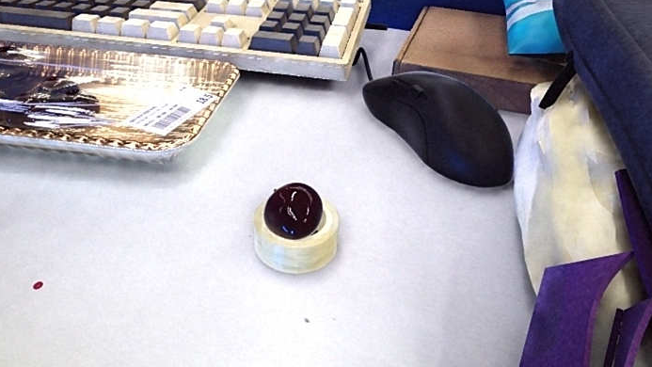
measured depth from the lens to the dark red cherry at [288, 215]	21 centimeters.
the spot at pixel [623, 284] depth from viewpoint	17 centimeters.
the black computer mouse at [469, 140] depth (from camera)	27 centimeters.
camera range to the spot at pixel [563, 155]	21 centimeters.
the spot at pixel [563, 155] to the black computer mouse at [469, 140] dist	7 centimeters.
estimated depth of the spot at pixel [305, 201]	21 centimeters.
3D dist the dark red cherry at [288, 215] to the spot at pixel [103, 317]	9 centimeters.
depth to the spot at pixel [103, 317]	19 centimeters.
